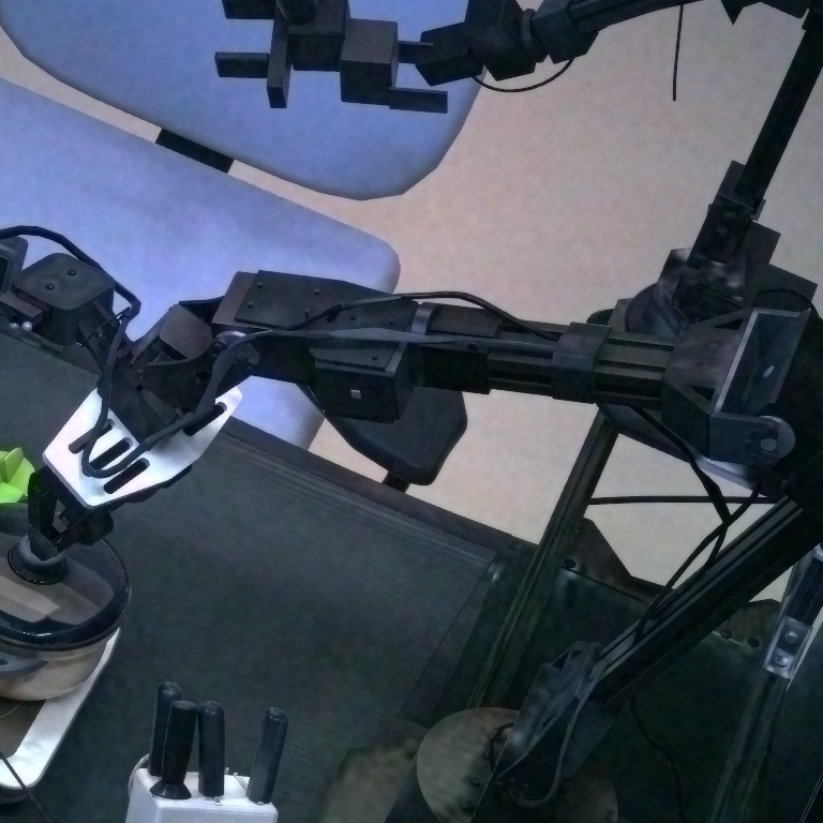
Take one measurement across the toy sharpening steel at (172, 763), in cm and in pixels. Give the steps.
Actual size ≈ 5.4 cm
Opposite edges: (170, 799), (176, 701)
Size in pixels = √((176 - 170)² + (799 - 701)²) = 98 px
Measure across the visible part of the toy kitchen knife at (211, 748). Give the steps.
Actual size ≈ 5.3 cm
Opposite edges: (211, 701), (211, 797)
Size in pixels = 797 - 701 = 96 px
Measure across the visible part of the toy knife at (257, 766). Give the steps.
Actual size ≈ 5.3 cm
Opposite edges: (249, 799), (272, 707)
Size in pixels = √((272 - 249)² + (799 - 707)²) = 95 px
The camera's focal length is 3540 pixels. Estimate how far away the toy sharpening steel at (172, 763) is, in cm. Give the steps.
Depth = focal length · actual size / size in pixels = 3540 · 5.4 / 98 = 195.1 cm
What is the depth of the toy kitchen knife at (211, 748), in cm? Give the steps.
Depth = focal length · actual size / size in pixels = 3540 · 5.3 / 96 = 195.4 cm
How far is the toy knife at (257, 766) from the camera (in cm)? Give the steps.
Depth = focal length · actual size / size in pixels = 3540 · 5.3 / 95 = 197.5 cm
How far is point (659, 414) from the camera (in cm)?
249.0
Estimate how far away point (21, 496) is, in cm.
225.3
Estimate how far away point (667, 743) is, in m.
2.29
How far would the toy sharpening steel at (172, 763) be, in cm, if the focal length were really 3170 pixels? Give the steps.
Depth = focal length · actual size / size in pixels = 3170 · 5.4 / 98 = 174.7 cm
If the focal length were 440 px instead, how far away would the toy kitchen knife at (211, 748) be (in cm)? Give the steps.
Depth = focal length · actual size / size in pixels = 440 · 5.3 / 96 = 24.3 cm
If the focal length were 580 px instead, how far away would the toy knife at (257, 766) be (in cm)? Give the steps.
Depth = focal length · actual size / size in pixels = 580 · 5.3 / 95 = 32.4 cm
